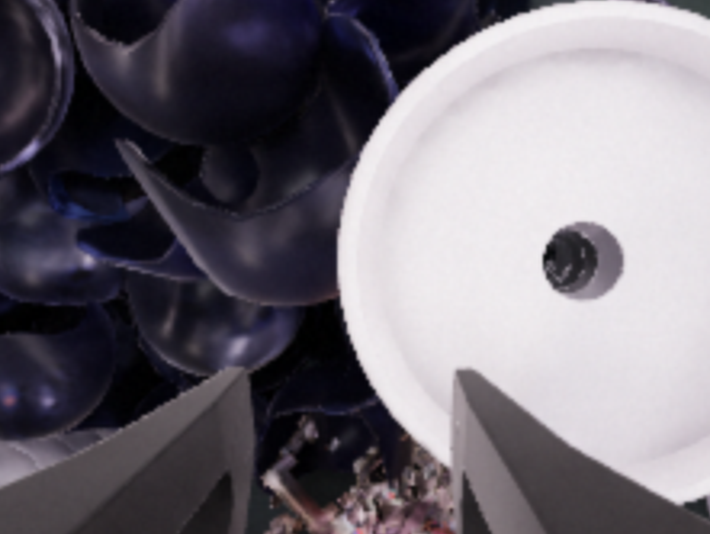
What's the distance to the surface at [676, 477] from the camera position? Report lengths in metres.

0.130 metres

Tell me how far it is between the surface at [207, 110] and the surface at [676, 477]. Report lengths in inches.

8.2 inches

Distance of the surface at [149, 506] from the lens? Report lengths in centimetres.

6.2 centimetres

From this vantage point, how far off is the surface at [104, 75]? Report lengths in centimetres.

27.5 centimetres

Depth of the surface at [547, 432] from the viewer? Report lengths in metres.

0.068 metres

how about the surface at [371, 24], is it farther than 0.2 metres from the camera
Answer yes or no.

yes

